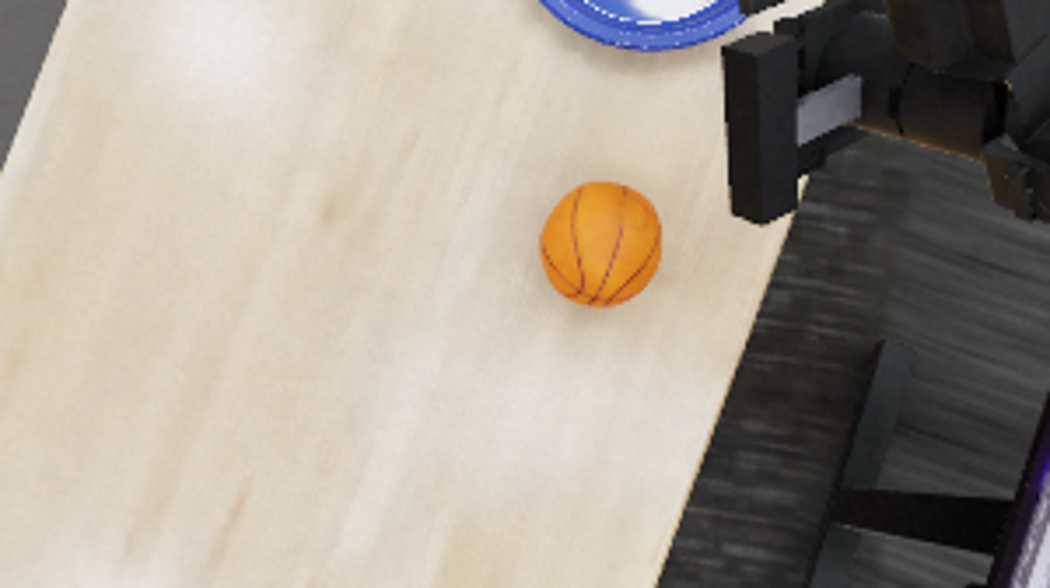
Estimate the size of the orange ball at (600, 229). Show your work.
Physical span ~ 8.5 cm
Opposite edges: (600, 182), (600, 308)
Span in the image = 308 - 182 = 126 px
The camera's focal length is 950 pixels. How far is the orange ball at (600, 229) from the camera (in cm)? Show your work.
Distance from the camera = focal length * physical span / span in the image = 950 * 8.5 / 126 = 64.1 cm
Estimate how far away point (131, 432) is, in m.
0.735
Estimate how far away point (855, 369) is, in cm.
168.7
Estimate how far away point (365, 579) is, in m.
0.720
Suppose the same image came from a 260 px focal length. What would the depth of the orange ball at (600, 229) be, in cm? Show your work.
Distance from the camera = focal length * physical span / span in the image = 260 * 8.5 / 126 = 17.5 cm
